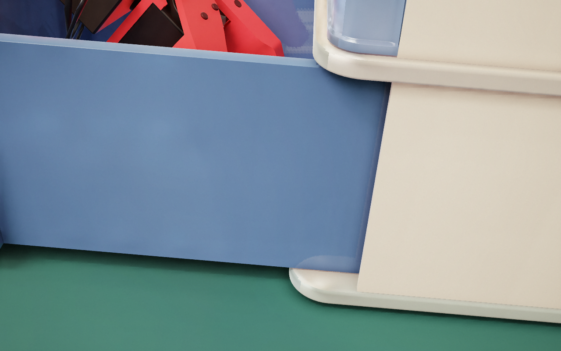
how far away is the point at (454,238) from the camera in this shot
Close to 19.5 centimetres.
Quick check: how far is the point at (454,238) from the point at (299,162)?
About 4.8 centimetres, straight-line.
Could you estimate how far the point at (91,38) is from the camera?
Looks like 30.1 centimetres.
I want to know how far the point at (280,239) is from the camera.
Roughly 20.8 centimetres.
